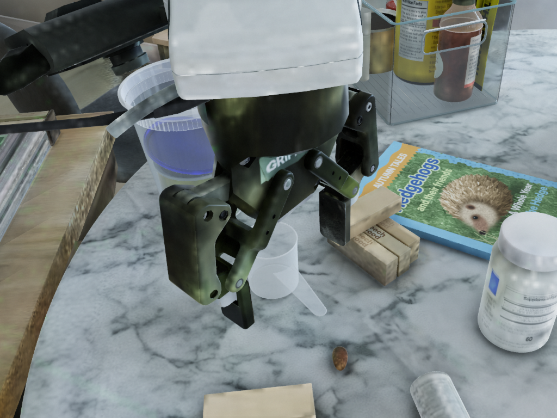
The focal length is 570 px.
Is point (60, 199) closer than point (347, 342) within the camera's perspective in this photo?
No

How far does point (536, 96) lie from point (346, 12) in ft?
2.02

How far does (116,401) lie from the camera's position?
0.41 meters

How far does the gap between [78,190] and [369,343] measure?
0.41 metres

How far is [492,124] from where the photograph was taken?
0.67 m

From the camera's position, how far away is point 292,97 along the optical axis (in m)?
0.25

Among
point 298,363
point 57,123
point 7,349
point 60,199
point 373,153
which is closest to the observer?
point 57,123

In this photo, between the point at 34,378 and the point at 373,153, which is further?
the point at 34,378

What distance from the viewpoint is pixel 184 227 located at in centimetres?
26.4

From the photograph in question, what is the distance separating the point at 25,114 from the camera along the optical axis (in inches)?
29.96

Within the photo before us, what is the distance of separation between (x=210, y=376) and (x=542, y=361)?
24.2 centimetres

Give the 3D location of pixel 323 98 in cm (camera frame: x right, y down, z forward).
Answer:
(2.0, -4.9, 25.4)

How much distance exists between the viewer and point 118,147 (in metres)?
1.26

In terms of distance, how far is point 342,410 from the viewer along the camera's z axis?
1.293ft

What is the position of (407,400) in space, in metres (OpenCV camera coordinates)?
(0.090, 0.133, 0.396)

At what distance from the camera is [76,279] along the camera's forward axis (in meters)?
0.52

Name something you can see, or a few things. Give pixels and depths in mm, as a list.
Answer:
- block [407,237]: 490 mm

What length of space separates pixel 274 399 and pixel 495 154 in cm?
38.6
